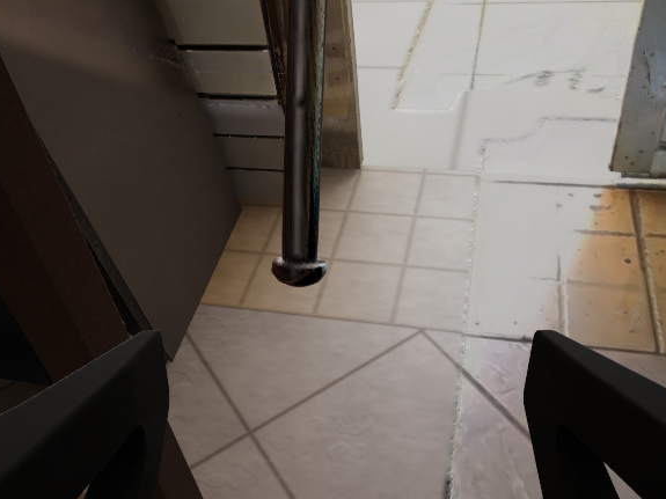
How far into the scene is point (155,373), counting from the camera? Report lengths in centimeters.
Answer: The camera is 10.1 cm from point (155,373).
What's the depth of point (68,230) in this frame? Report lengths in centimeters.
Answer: Approximately 43.0 cm.
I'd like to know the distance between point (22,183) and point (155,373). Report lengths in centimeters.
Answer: Just about 32.5 cm.
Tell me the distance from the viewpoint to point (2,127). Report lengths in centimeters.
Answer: Looks like 36.5 cm.
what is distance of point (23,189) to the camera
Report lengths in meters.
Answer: That's 0.385 m.
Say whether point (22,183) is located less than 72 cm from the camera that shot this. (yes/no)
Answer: yes
